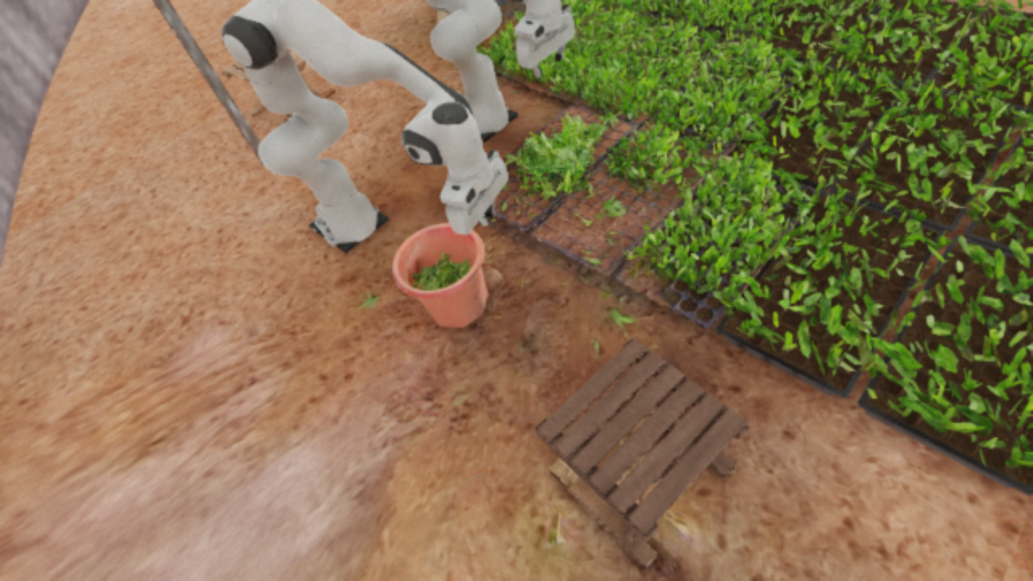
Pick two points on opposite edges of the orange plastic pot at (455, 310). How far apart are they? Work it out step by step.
Actual size ≈ 24.7 cm
Edges: (413, 235), (484, 306)
Size in the image = √((484 − 413)² + (306 − 235)²) = 100 px
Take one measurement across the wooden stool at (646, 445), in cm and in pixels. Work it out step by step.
Actual size ≈ 23.7 cm
Edges: (585, 384), (688, 487)
Size in the image = √((688 − 585)² + (487 − 384)²) = 146 px
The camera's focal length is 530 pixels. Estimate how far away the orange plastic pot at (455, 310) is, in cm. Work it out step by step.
Depth = focal length × actual size / size in the image = 530 × 24.7 / 100 = 130.9 cm
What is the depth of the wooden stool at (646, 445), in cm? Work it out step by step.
Depth = focal length × actual size / size in the image = 530 × 23.7 / 146 = 86.0 cm
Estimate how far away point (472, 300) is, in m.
1.291
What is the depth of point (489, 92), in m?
1.742
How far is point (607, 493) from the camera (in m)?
0.842
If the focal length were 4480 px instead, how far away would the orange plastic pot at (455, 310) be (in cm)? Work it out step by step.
Depth = focal length × actual size / size in the image = 4480 × 24.7 / 100 = 1106.6 cm
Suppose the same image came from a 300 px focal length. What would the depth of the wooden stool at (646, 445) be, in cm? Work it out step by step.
Depth = focal length × actual size / size in the image = 300 × 23.7 / 146 = 48.7 cm
